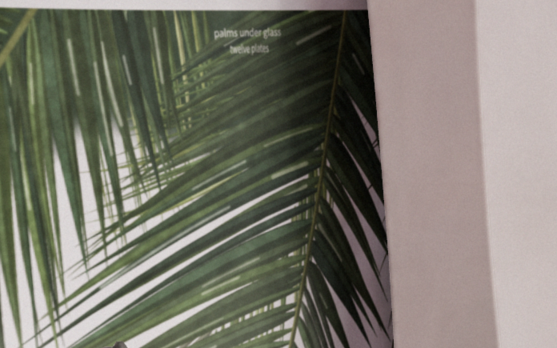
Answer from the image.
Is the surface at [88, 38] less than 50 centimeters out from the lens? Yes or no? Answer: yes
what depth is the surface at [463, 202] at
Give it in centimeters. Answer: around 23.1 centimeters
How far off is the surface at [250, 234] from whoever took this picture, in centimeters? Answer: around 25.5 centimeters
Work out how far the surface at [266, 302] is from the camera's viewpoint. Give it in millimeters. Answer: around 259 millimeters
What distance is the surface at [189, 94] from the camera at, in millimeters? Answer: around 243 millimeters
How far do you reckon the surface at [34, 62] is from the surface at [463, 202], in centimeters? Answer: around 11.1 centimeters
